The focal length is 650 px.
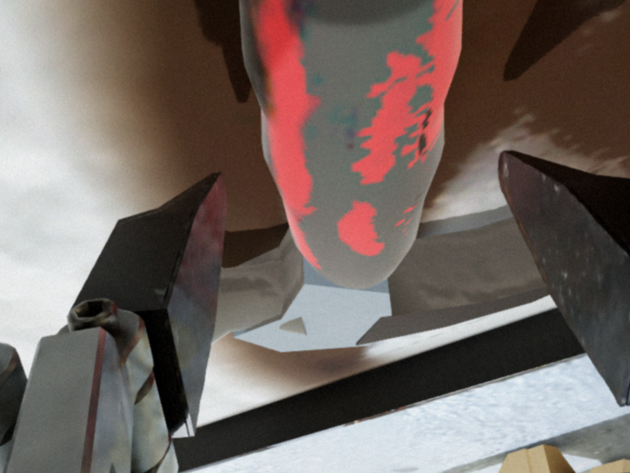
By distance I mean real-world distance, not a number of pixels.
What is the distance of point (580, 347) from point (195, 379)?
170mm

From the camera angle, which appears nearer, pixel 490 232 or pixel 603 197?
pixel 603 197

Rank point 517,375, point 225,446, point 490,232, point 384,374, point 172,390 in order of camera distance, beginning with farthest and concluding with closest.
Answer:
point 225,446, point 384,374, point 517,375, point 490,232, point 172,390

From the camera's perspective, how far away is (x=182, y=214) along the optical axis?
0.327 feet

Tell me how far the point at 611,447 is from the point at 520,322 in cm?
12.6

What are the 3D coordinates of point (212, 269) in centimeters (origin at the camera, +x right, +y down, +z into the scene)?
(-1.7, 0.6, 11.1)

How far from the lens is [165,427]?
0.255 feet

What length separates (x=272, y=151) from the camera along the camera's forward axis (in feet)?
0.389

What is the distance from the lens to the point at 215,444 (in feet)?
0.996

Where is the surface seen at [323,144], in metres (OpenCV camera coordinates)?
(0.001, -0.015, 0.105)

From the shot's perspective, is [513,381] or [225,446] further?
[225,446]

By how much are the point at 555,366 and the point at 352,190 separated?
147 mm

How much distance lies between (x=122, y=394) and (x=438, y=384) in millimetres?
200

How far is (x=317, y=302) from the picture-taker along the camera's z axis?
0.545 ft

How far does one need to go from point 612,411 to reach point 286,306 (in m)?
0.175

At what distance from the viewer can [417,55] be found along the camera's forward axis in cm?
9.1

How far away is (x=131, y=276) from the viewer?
0.084 m

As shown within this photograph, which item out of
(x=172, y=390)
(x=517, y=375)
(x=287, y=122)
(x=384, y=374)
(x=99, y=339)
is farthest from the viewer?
(x=384, y=374)

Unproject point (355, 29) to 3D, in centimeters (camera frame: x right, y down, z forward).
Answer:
(0.5, -2.7, 8.4)

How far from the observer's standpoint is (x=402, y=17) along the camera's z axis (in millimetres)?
84

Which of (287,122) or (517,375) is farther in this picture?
(517,375)

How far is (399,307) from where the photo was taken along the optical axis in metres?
0.177

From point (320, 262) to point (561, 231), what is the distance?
0.058 metres
